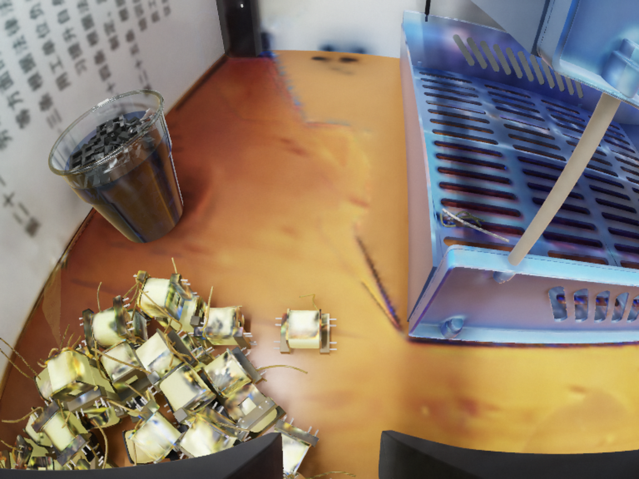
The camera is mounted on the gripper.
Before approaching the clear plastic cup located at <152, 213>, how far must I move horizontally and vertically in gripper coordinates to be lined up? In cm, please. Left: 8.4 centimetres, up: 7.3 centimetres.
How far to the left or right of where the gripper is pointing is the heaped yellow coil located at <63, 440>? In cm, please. Left: 9.6 centimetres.
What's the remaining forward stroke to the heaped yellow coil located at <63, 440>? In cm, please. 0.7 centimetres.
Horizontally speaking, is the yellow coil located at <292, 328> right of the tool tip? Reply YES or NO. NO.
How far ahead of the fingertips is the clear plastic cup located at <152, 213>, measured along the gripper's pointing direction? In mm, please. 69 millimetres.
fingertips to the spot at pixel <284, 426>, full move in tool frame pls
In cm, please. Left: 1.6 centimetres, down: 1.2 centimetres, forward: 3.8 centimetres.
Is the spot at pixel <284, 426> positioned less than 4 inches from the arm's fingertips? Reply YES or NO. YES.
